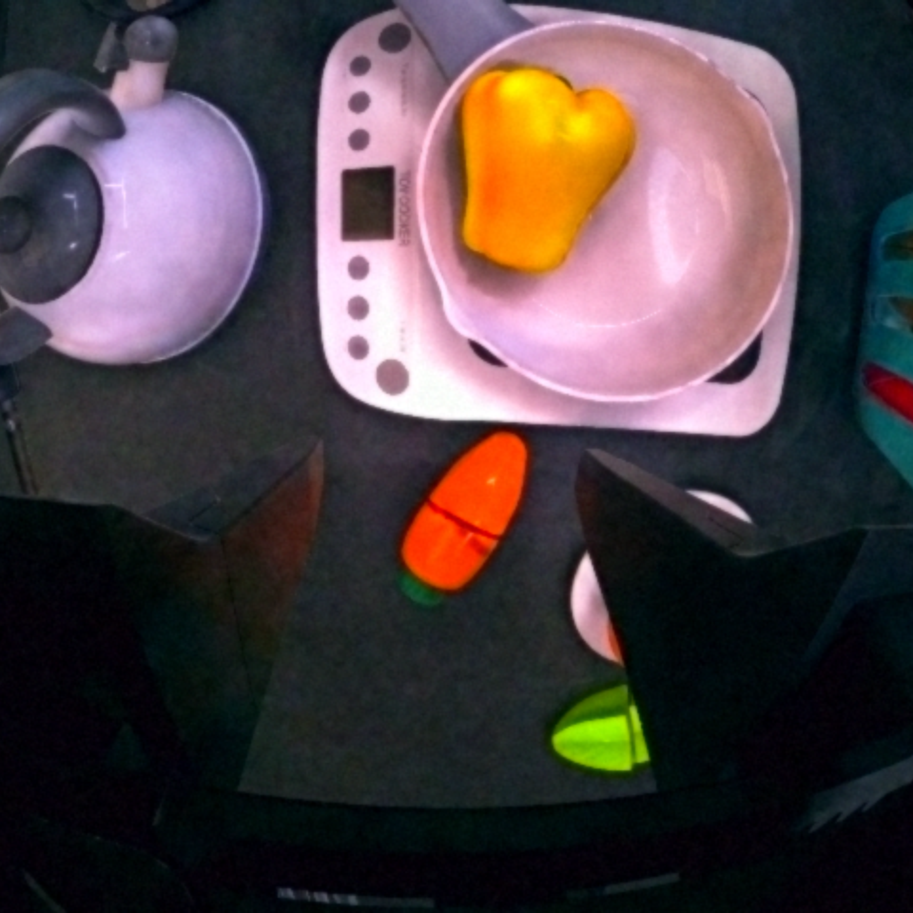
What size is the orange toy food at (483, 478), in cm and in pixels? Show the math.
True size: about 3.9 cm
Opposite edges: (464, 519), (507, 432)
Size in the image = sqrt((507 - 464)^2 + (519 - 432)^2) = 97 px
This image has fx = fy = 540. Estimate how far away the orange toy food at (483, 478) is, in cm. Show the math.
Distance from the camera = focal length * true size / size in the image = 540 * 3.9 / 97 = 21.7 cm
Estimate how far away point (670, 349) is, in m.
0.165
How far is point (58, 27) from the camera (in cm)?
18.0
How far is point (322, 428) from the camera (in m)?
0.239
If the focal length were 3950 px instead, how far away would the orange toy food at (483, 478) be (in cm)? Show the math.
Distance from the camera = focal length * true size / size in the image = 3950 * 3.9 / 97 = 158.8 cm
